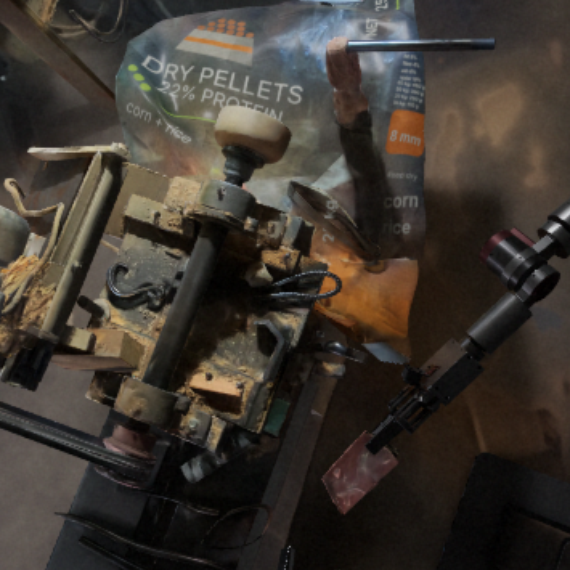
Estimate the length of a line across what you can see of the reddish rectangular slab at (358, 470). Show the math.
Actual span ≈ 7.4 cm
Edges: (342, 454), (374, 486)
Span in the image = √((374 - 342)² + (486 - 454)²) = 45 px
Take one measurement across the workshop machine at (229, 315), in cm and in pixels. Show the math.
Actual span ≈ 42.2 cm
Edges: (171, 434), (281, 210)
Span in the image = √((281 - 171)² + (434 - 210)²) = 250 px
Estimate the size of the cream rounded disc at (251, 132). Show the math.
Actual span ≈ 12.5 cm
Edges: (217, 120), (287, 146)
Span in the image = √((287 - 217)² + (146 - 120)²) = 75 px
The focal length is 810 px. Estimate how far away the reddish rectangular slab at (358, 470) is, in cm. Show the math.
Distance from the camera = focal length × actual span / span in the image = 810 × 7.4 / 45 = 133.2 cm
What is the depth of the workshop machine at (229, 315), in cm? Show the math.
Distance from the camera = focal length × actual span / span in the image = 810 × 42.2 / 250 = 136.7 cm
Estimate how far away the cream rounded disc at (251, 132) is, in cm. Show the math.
Distance from the camera = focal length × actual span / span in the image = 810 × 12.5 / 75 = 135.0 cm
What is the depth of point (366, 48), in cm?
139.9
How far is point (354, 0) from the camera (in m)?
1.784
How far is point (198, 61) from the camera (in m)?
1.729
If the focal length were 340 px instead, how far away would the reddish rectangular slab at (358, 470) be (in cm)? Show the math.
Distance from the camera = focal length × actual span / span in the image = 340 × 7.4 / 45 = 55.9 cm
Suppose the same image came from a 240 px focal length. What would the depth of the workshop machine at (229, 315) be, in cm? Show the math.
Distance from the camera = focal length × actual span / span in the image = 240 × 42.2 / 250 = 40.5 cm
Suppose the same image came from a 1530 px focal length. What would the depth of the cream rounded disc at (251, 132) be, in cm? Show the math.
Distance from the camera = focal length × actual span / span in the image = 1530 × 12.5 / 75 = 255.0 cm
